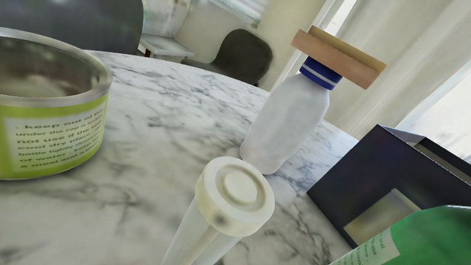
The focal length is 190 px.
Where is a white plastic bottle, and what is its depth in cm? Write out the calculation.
Location: (273, 122)
Edges: (260, 109), (306, 139)
Size in the image = sqrt((306 - 260)**2 + (139 - 109)**2) = 55 px
Physical size ~ 5.9 cm
Depth = focal length * physical size / size in the image = 190 * 5.9 / 55 = 20.4 cm
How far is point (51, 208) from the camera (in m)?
0.114
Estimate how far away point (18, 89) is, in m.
0.152
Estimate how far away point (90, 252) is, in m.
0.107
